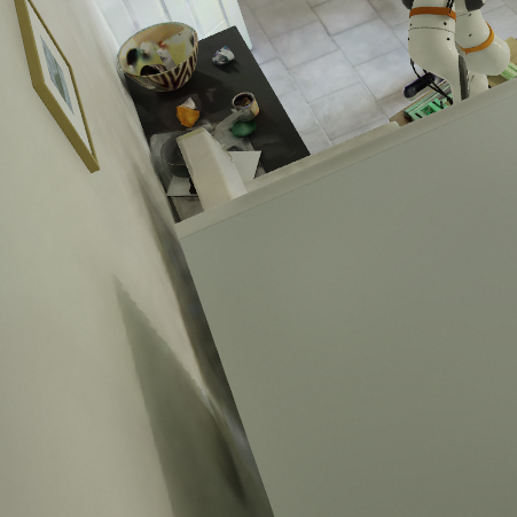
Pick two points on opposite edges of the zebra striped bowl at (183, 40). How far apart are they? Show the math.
Physical size ~ 31.5 cm
Edge pixels: (117, 56), (197, 56)
Size in pixels = 197 - 117 = 80 px
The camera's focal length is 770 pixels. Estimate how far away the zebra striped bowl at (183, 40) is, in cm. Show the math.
Distance = focal length * physical size / size in pixels = 770 * 31.5 / 80 = 303.2 cm
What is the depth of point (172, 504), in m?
1.032
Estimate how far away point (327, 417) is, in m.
1.040
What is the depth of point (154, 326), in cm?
144.5
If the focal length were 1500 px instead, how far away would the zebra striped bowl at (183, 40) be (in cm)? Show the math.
Distance = focal length * physical size / size in pixels = 1500 * 31.5 / 80 = 590.6 cm
